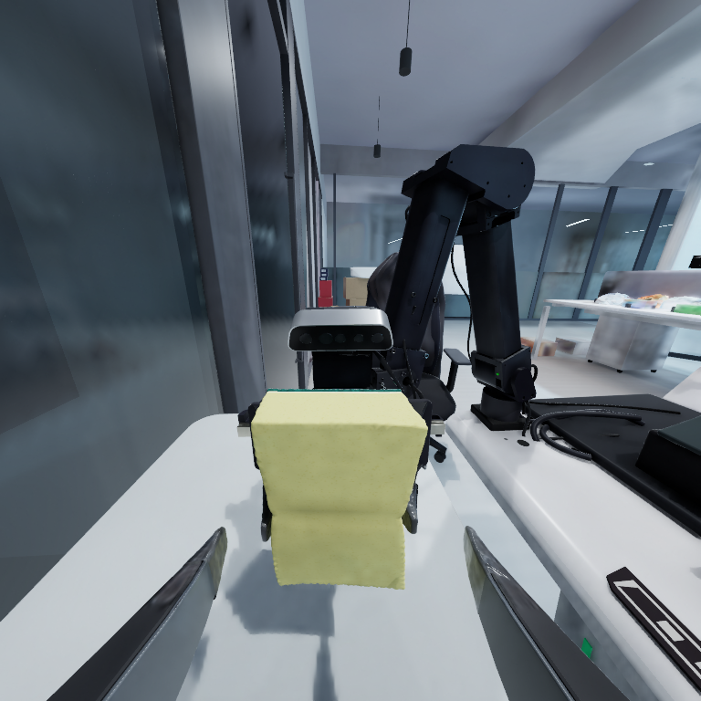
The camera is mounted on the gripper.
Input: Is the spot at (684, 419) out past 920 mm from the camera? (yes/no)
Output: no
Input: i need the depth for the spot at (392, 414)
Output: approximately 101 mm
Input: Estimate the distance that separates the spot at (684, 419) and the spot at (392, 414).
Output: approximately 622 mm
Input: Would you say the spot at (469, 232) sits under 570 mm away from the camera? (yes/no)
Output: yes
Input: quick check: the spot at (609, 586) or the spot at (268, 520) closer to cam?
Output: the spot at (268, 520)
Input: Checking: how far is the spot at (57, 612) from my camera right now?
Output: approximately 216 mm
Input: Estimate the real-world distance between the spot at (268, 520) and the spot at (57, 612).
Output: approximately 286 mm
